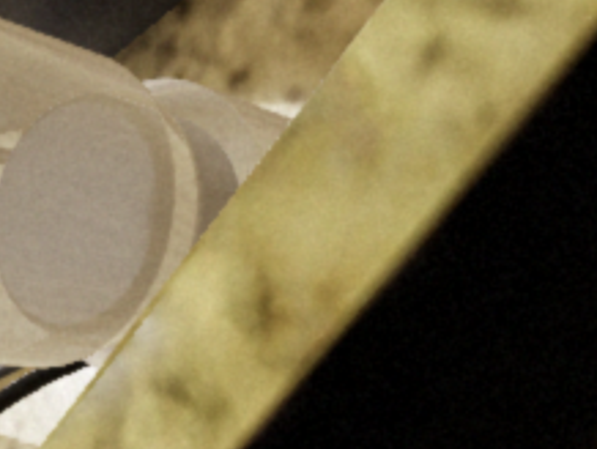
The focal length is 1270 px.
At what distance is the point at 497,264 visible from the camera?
136mm

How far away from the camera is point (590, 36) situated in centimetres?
11.6

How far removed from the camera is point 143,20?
28.4 cm

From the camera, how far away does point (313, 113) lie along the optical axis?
13.2cm

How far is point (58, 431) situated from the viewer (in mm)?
146

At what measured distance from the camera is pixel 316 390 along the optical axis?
13.1cm

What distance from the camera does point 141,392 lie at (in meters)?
0.140
